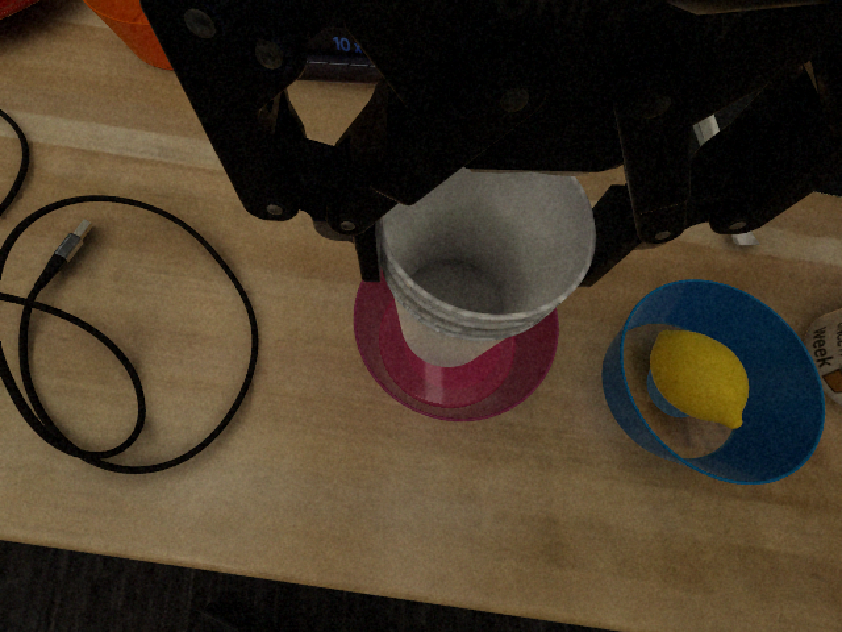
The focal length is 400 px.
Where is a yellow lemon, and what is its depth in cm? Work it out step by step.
Location: (705, 387)
Endpoints: (688, 414), (711, 338)
Size in the image = sqrt((711 - 688)**2 + (414 - 338)**2) = 79 px
Actual size ~ 4.8 cm
Depth = focal length * actual size / size in the image = 400 * 4.8 / 79 = 24.3 cm
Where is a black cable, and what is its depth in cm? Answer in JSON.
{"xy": [65, 248], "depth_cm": 26.8}
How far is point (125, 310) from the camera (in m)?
0.270
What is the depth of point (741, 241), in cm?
30.8
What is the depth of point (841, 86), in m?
0.073
